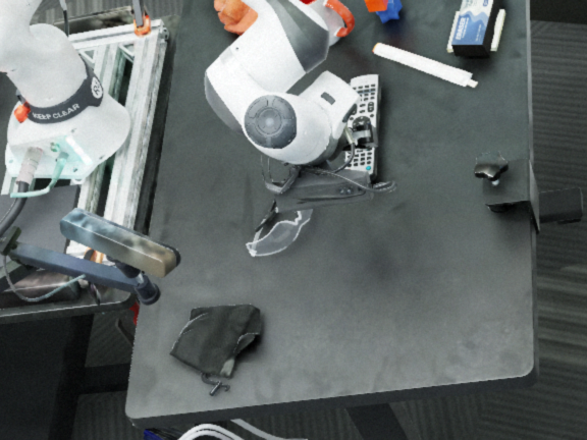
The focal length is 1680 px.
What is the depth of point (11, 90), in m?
2.993
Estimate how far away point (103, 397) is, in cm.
355.1
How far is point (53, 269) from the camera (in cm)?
234.2
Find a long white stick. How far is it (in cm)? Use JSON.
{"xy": [446, 73], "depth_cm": 259.6}
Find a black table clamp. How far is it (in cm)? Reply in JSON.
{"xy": [503, 186], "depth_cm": 237.7}
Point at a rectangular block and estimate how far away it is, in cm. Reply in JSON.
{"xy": [476, 23], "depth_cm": 259.5}
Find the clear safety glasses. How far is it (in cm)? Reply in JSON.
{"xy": [291, 229], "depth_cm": 249.8}
